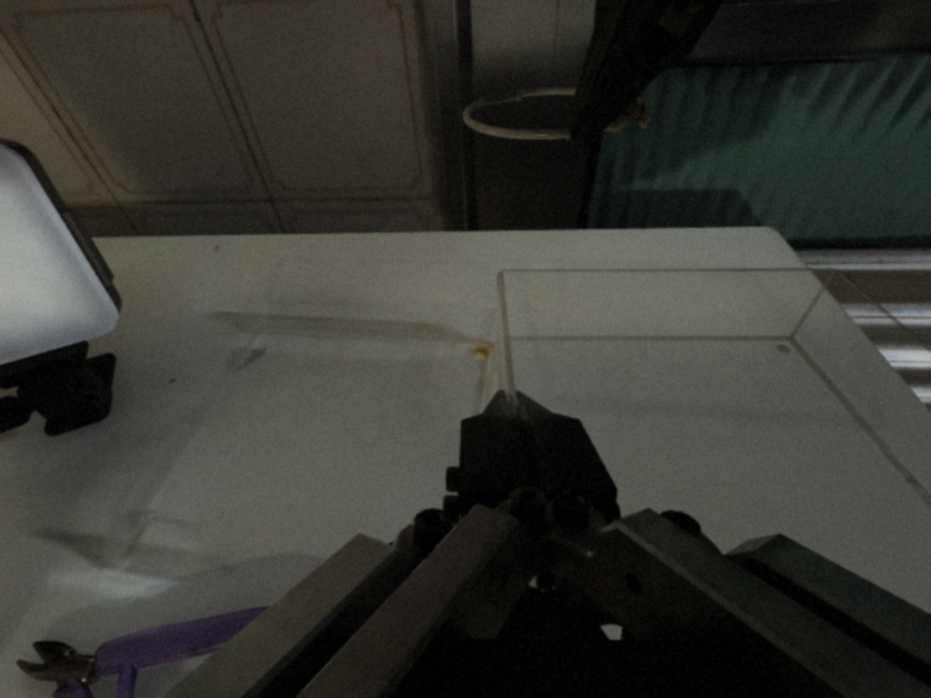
Question: If the end effector travels 15 centimeters straight along where it's pointed, does it stop short of the charm bangle seen at (495, 99)? (yes/no)
Answer: No.

Question: The gripper should point straight at the charm bangle seen at (495, 99). How far must it move in each in-plane direction, in cm?
Answer: Needs 0.1 centimeters to the left and 10.1 centimeters up to point at the charm bangle seen at (495, 99).

